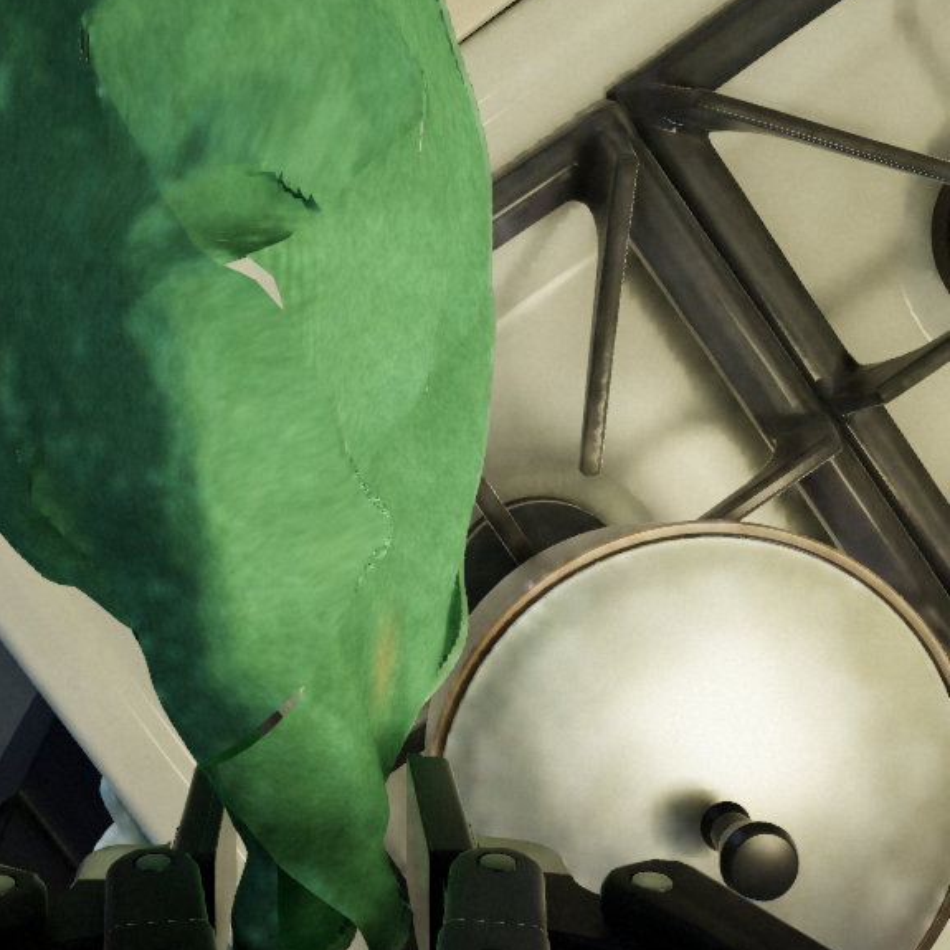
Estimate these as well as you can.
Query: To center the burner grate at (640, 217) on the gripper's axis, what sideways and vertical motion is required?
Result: It's 110 mm right and 113 mm up in the gripper's frame.
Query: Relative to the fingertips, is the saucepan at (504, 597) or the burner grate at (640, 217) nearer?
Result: Closer one's the saucepan.
